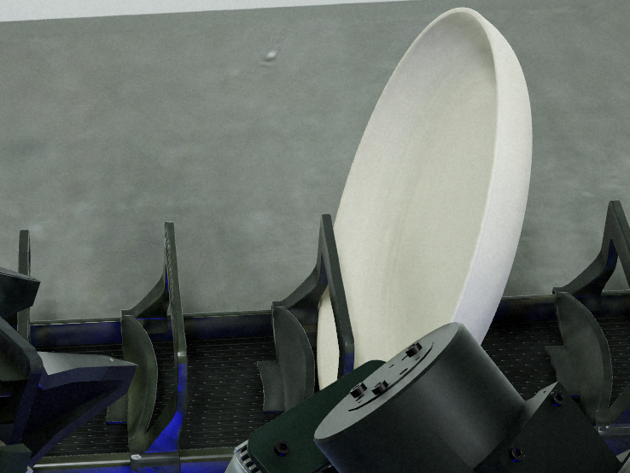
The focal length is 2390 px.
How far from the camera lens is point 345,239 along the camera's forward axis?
1.146 meters

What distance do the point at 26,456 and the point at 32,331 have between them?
0.448 m

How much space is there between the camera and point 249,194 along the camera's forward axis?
1.261 meters

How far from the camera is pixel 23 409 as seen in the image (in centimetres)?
70.6

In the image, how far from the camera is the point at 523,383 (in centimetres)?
111.2

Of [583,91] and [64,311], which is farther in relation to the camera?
[583,91]

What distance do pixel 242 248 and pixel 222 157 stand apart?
87 millimetres

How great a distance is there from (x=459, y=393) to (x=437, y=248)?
13.11 inches

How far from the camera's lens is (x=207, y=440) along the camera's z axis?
1077 mm

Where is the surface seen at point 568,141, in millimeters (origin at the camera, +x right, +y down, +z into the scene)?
(138, -52, 1306)

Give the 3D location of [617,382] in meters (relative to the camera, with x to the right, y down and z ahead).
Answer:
(0.141, 0.068, 1.114)

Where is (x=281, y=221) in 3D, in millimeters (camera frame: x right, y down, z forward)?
(-18, -8, 1240)

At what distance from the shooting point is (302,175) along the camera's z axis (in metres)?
1.277

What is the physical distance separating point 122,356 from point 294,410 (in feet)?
1.073

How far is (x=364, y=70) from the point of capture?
1367 mm

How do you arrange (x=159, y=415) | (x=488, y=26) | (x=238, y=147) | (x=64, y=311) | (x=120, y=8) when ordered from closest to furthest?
(x=488, y=26)
(x=159, y=415)
(x=64, y=311)
(x=238, y=147)
(x=120, y=8)

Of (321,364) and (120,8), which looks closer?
(321,364)

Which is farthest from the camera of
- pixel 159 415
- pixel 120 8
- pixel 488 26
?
pixel 120 8

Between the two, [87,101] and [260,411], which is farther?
[87,101]

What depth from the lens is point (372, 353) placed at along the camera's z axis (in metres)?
1.112

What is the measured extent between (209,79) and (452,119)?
0.944ft

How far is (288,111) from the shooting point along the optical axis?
4.364 ft

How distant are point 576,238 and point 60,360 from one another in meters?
0.530
